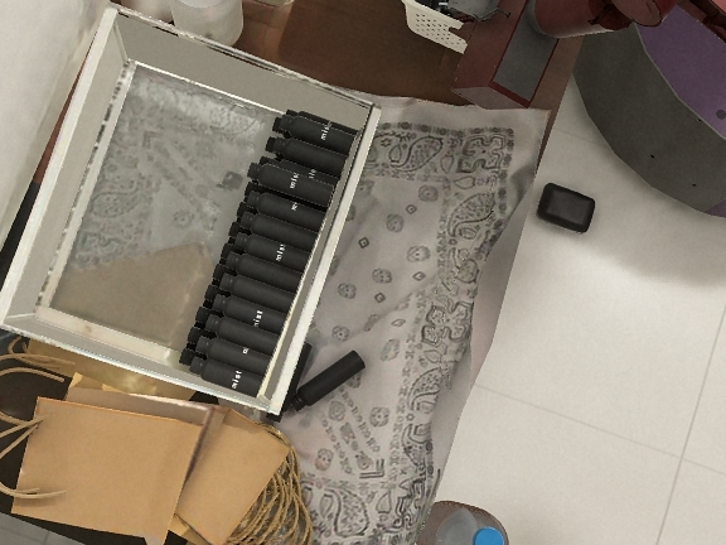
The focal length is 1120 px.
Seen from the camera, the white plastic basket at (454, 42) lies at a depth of 117.0 cm.
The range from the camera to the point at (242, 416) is 111.4 cm.
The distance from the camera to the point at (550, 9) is 91.4 cm.
